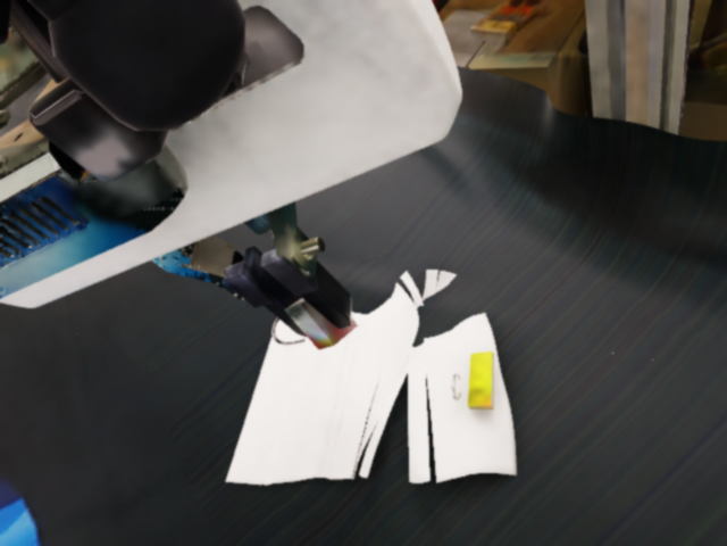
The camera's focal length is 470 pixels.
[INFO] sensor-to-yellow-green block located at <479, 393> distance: 235mm
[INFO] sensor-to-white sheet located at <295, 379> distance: 301mm
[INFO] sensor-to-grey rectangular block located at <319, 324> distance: 215mm
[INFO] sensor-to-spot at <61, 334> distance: 444mm
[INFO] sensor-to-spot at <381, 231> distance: 361mm
